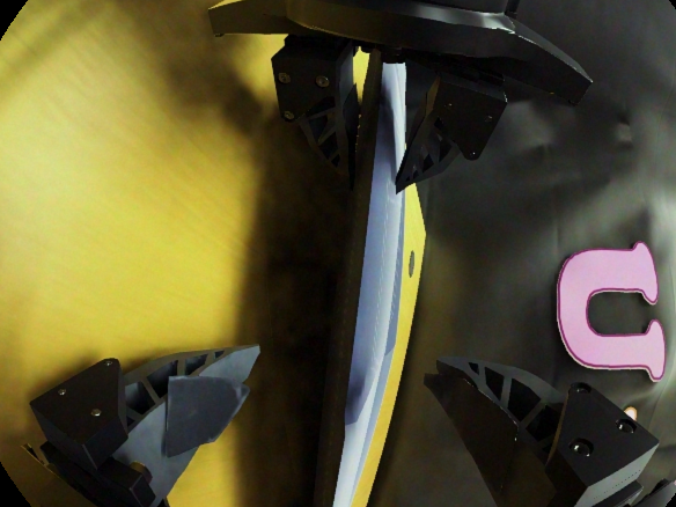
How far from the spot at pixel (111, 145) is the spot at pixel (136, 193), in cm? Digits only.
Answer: 2.1
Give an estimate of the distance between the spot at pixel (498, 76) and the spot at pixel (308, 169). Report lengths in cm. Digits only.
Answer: 13.9
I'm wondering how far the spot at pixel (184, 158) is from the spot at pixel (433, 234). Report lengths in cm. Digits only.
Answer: 72.2
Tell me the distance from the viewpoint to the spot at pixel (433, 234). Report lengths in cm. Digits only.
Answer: 74.4
